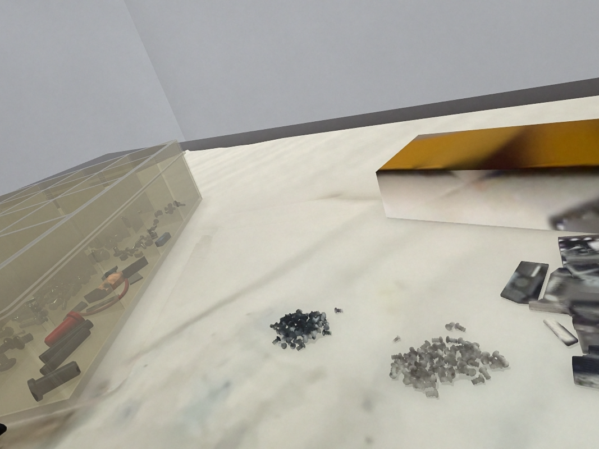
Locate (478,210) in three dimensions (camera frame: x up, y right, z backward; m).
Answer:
(0.006, 0.082, -0.170)

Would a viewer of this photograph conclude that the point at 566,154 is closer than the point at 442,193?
Yes

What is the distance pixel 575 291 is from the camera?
117 mm

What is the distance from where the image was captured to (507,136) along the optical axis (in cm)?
18.5

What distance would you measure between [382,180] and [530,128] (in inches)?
3.03

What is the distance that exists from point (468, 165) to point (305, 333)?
0.103 metres

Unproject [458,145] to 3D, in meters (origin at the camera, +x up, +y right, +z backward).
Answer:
(0.041, 0.083, -0.195)

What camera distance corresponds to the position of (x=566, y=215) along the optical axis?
147mm

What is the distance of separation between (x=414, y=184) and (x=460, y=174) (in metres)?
0.024

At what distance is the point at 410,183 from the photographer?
187mm

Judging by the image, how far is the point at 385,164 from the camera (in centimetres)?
20.4

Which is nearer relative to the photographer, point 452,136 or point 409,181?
point 409,181

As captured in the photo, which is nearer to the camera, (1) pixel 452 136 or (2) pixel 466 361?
(2) pixel 466 361

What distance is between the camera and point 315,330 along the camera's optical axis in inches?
5.49

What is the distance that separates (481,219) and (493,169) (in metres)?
0.026

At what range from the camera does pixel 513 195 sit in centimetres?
15.6

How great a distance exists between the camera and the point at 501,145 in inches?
6.98
